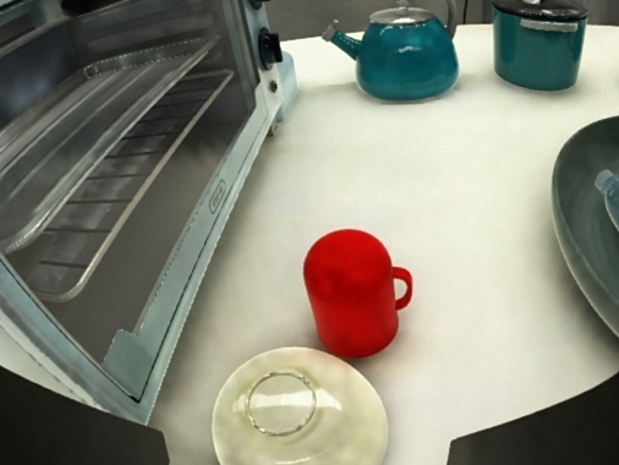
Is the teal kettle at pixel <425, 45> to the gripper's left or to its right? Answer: right
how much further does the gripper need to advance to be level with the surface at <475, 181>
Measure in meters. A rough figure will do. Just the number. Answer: 0.21
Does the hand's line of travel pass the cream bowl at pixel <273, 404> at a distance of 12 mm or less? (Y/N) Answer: N
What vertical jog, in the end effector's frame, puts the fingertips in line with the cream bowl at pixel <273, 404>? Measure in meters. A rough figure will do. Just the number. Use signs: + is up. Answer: -0.02
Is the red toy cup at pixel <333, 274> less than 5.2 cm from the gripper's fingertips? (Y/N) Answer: N
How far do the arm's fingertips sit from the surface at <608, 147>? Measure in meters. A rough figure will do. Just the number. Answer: 0.31
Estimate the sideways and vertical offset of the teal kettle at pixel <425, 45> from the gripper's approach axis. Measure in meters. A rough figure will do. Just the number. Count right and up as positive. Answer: [0.10, 0.20]
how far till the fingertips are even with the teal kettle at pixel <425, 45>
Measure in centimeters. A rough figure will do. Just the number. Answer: 31
